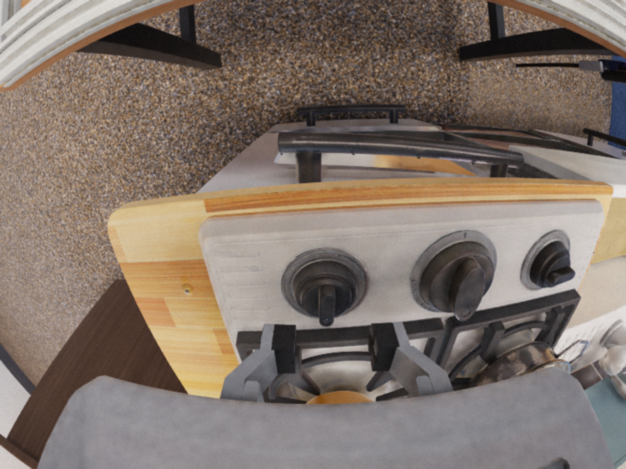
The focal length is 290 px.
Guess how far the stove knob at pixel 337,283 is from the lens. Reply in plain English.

About 14.2cm from the camera.

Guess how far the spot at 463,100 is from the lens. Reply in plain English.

About 59.0cm from the camera.

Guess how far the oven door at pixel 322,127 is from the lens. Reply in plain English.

About 46.8cm from the camera.

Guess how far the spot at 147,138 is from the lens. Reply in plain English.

About 62.6cm from the camera.

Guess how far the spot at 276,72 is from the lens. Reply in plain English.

About 57.0cm from the camera.

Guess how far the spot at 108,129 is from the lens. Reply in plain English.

About 60.6cm from the camera.

